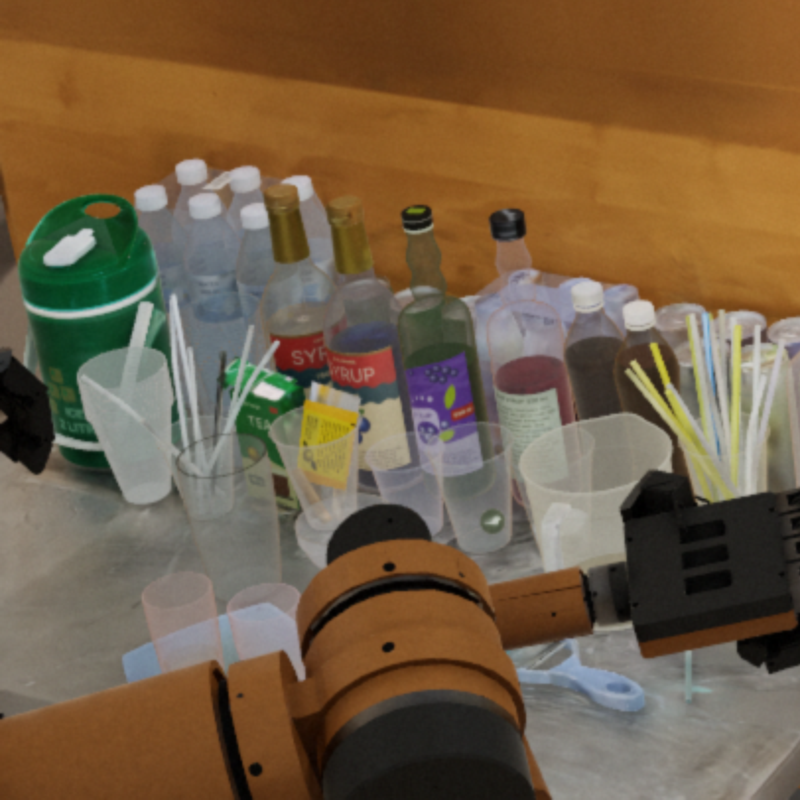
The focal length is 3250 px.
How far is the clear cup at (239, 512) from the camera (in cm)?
283.9
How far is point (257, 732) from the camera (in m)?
1.908
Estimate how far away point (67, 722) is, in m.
1.922
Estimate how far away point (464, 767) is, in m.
1.878
